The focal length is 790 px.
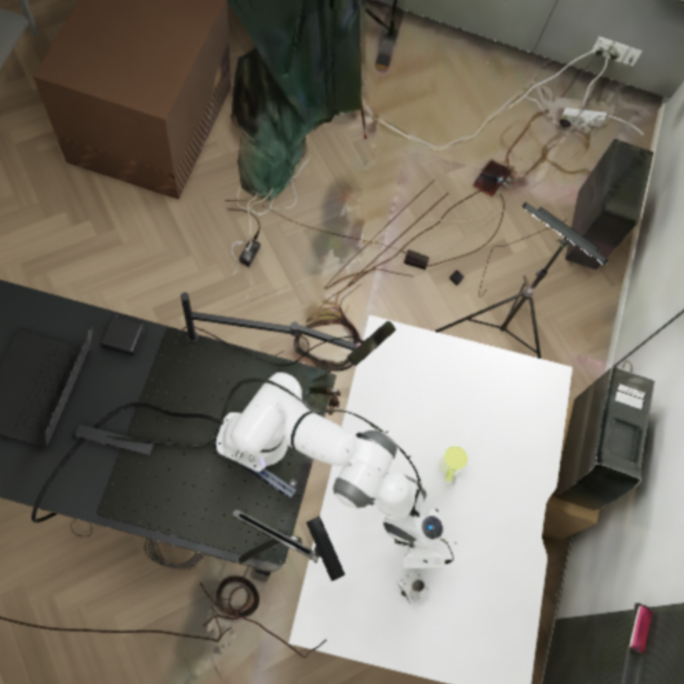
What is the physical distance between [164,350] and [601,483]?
5.279ft

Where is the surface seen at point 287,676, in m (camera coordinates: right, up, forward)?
(-0.218, -1.341, 3.196)

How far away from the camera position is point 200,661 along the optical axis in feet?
10.447

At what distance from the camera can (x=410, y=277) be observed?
390.8 cm

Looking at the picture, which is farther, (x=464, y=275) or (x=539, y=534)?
(x=464, y=275)

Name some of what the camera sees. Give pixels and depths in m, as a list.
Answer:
- laptop (51, 373): 2.597 m
- small computer (115, 335): 2.640 m
- brown carton (164, 120): 3.354 m

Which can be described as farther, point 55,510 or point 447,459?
point 447,459

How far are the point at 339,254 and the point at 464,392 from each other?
4.075ft

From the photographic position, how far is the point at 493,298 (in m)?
3.913

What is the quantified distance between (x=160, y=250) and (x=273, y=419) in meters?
1.890

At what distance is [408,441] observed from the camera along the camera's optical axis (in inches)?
112.32

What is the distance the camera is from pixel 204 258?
12.579 ft

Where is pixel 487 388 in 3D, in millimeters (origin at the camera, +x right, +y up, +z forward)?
(543, -172, 2959)

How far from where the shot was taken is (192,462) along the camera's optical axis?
8.336 feet

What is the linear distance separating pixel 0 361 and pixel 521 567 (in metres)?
1.878

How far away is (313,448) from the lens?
2.082 metres

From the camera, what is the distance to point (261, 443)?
2.177m
